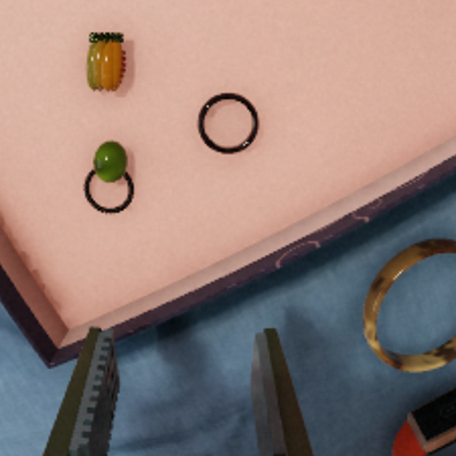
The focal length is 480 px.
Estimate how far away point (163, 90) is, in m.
0.171
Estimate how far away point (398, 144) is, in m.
0.173
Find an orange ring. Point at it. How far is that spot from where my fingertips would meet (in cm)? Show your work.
Where the fingertips would meet: pixel (183, 360), depth ≈ 14.1 cm
Orange ring: pixel (106, 47), depth ≈ 15.8 cm
Forward = object depth − fingertip depth = 15.8 − 14.1 = 1.7 cm
Right of the fingertips ≈ -2.6 cm
Down from the fingertips ≈ -10.0 cm
Straight-line distance = √(forward² + right² + down²) = √(1.7² + (-2.6)² + (-10.0)²) = 10.5 cm
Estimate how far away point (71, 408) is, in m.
0.106
